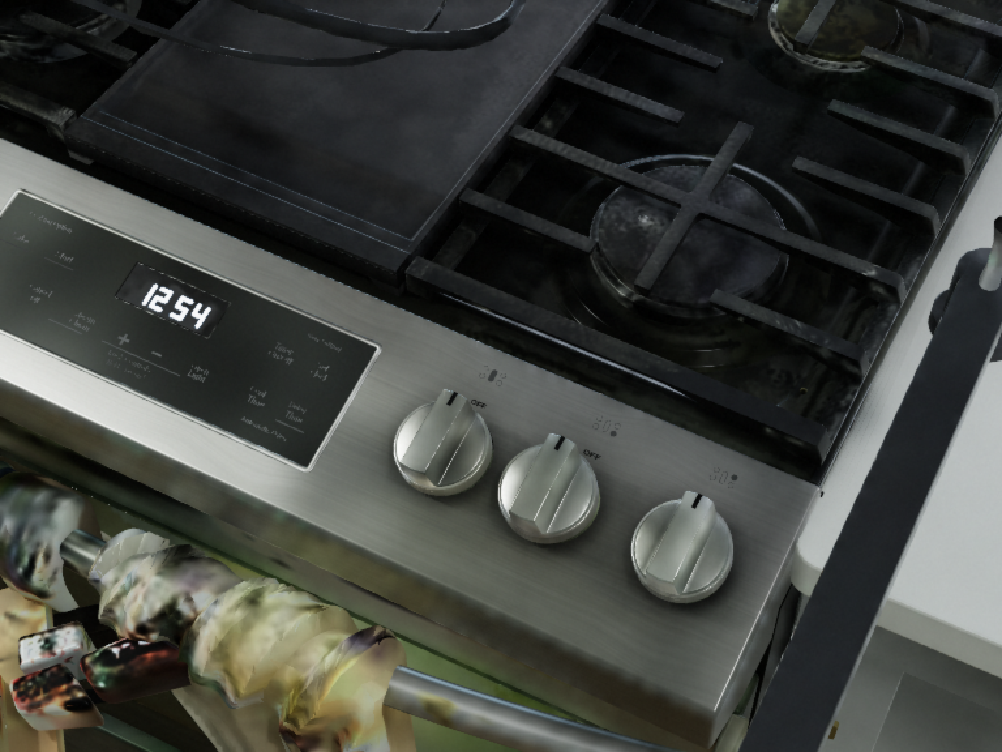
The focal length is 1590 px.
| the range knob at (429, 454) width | 51 millimetres |
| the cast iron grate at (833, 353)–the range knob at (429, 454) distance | 229 millimetres |
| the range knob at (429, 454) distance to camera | 822 millimetres |
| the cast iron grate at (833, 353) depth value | 880 millimetres |
